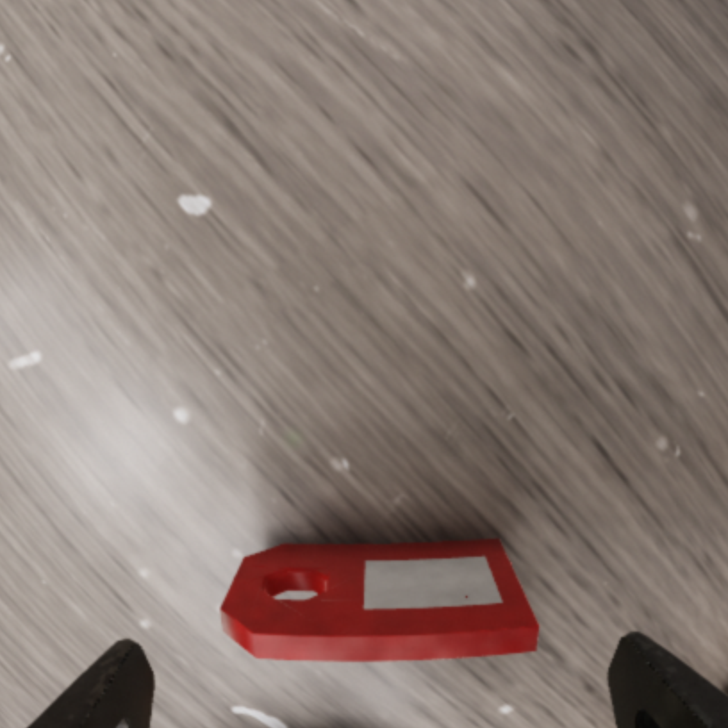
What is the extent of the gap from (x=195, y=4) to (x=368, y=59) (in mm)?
44

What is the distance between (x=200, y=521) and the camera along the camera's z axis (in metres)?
0.134

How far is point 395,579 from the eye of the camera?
11.6cm

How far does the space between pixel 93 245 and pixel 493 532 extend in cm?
11.4

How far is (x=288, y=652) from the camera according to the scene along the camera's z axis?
0.316 feet

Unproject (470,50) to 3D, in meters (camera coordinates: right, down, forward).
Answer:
(0.024, -0.069, 0.116)

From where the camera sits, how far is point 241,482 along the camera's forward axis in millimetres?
132

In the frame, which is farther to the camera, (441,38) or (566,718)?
(566,718)

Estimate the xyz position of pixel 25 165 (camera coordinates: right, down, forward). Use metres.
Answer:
(-0.082, -0.047, 0.122)

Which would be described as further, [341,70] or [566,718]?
[566,718]

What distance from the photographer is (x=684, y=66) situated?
115 mm

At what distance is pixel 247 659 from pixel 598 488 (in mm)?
98

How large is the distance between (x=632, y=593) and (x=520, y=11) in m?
0.145

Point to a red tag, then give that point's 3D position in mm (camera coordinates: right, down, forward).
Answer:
(430, 582), at (13, 44, 113)

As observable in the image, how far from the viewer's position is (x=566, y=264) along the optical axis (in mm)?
123

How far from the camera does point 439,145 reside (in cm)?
12.0

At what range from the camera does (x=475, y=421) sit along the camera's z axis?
0.129m
